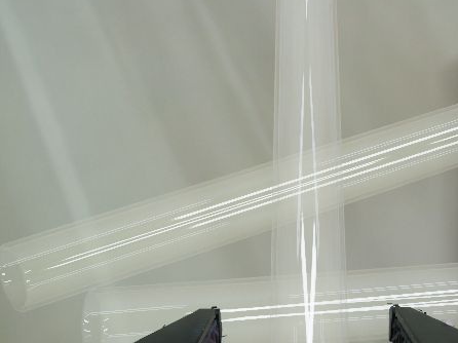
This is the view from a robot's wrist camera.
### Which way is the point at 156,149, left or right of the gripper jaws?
Left

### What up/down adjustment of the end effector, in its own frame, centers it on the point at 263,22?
0.025 metres up

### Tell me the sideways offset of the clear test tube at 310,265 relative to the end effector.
0.003 metres to the right

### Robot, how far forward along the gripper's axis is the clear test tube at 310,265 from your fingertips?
Approximately 0.023 metres

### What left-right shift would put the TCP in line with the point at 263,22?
0.008 metres to the left

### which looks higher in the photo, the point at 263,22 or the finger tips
The point at 263,22

